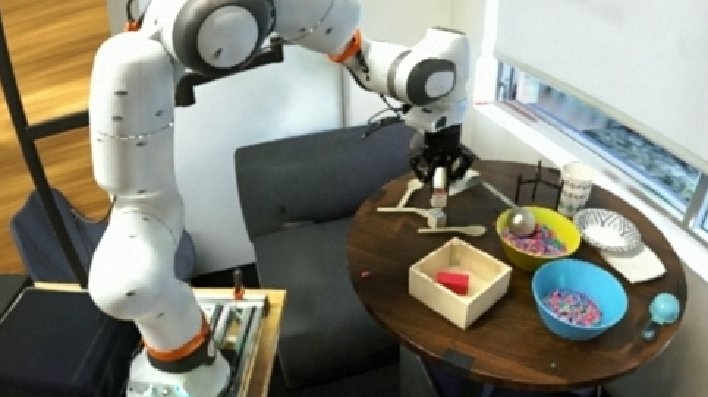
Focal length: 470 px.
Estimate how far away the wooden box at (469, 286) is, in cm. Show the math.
Physical span ≈ 15.1 cm
Edges: (424, 257), (494, 303)
Span in the image = sqrt((494 - 424)^2 + (303 - 257)^2) = 84 px
Distance from the camera = focal length * physical span / span in the image = 470 * 15.1 / 84 = 84.5 cm
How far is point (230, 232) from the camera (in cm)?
238.3
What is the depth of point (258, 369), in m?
0.90
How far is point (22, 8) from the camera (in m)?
1.27
